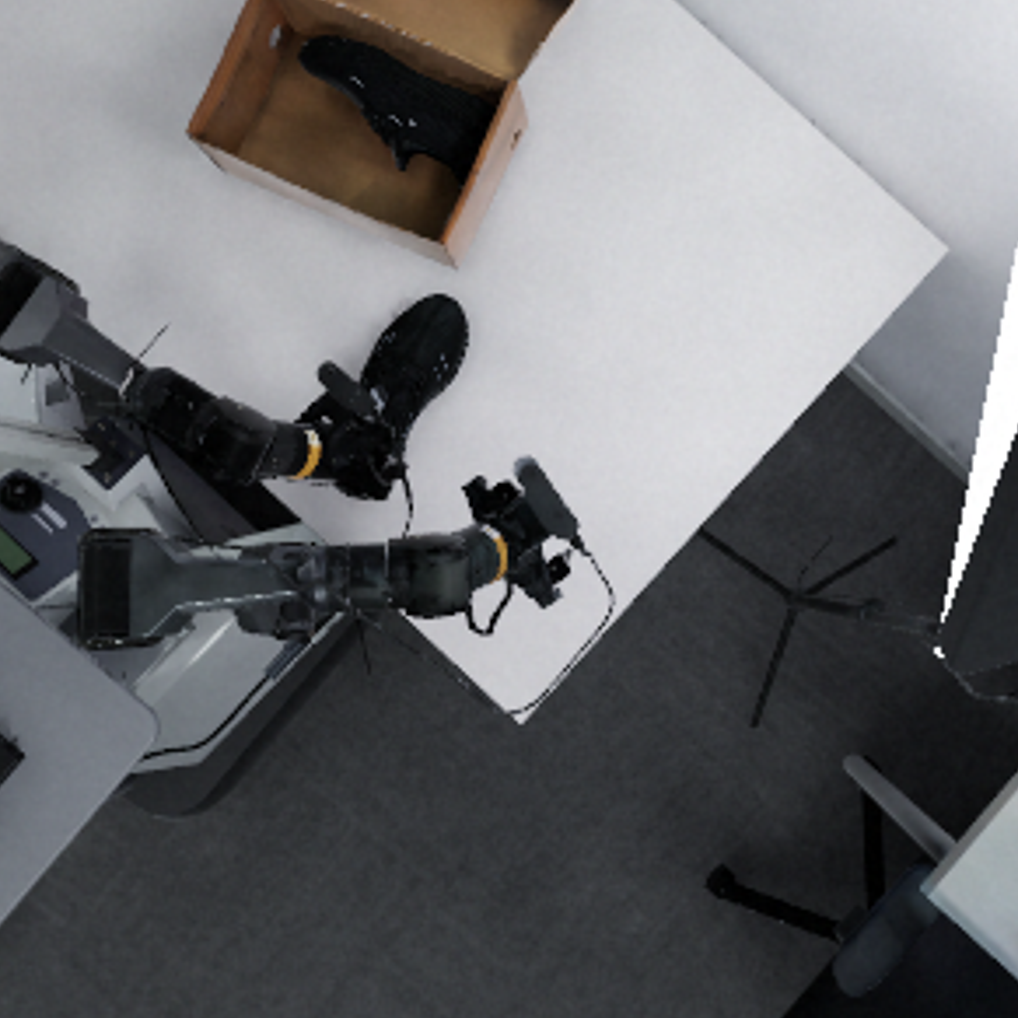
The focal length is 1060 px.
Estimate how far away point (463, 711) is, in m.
2.023
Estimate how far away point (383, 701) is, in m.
2.020
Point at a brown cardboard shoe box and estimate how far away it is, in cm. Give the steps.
Pixel: (491, 19)
Opposite edges: (245, 4), (527, 123)
Apparent size = √((527 − 245)² + (123 − 4)²) = 306 px
Real size ≈ 34.4 cm
Depth = focal length × real size / apparent size = 1060 × 34.4 / 306 = 119.2 cm
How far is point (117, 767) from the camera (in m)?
1.210
